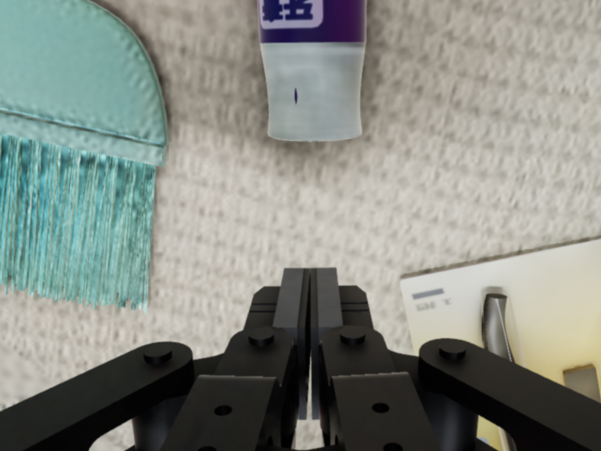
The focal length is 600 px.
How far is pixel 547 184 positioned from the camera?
0.728ft

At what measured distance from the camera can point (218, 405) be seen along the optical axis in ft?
0.28

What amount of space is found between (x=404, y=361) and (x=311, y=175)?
0.12 meters

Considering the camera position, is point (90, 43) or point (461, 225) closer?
point (90, 43)

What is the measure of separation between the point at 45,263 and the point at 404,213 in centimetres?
13.8

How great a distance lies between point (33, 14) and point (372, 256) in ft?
0.47

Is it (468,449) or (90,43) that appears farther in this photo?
(90,43)

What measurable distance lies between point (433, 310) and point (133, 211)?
12.1 cm

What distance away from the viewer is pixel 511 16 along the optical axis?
0.673 ft

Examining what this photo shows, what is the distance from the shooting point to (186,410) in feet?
0.28

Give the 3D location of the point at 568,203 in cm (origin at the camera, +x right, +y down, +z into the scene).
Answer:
(10.3, -0.9, 22.4)

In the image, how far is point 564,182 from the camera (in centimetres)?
22.2

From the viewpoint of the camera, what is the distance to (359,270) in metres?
0.23

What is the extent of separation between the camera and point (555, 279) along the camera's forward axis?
229 mm

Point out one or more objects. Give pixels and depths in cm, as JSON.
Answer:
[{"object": "teal hand broom", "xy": [20, 165], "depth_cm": 22.2}]

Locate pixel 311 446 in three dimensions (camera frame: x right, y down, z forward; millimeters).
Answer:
(5, 97, 258)

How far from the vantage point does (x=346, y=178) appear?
0.733ft

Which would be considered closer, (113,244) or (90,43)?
(90,43)
